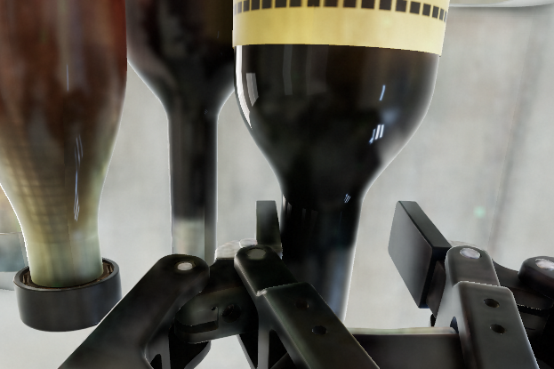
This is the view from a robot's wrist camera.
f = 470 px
measured fingertip distance to pixel (x=160, y=167)	13 centimeters
forward TCP travel left to pixel (x=245, y=200)	9 centimeters
pixel (x=517, y=197) from gripper fingertips	10 centimeters
end effector lateral offset to pixel (x=245, y=200)	Left: 3 centimeters
